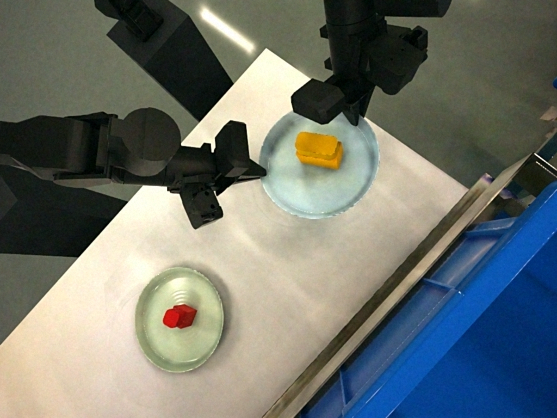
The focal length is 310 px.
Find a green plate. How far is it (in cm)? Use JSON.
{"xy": [159, 293], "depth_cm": 60.3}
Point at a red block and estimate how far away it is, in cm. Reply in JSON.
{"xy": [178, 315], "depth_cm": 52.2}
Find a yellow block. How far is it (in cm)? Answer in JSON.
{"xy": [315, 147], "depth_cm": 43.2}
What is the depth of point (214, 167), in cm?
42.3
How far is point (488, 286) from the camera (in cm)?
21.7
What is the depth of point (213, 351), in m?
0.533
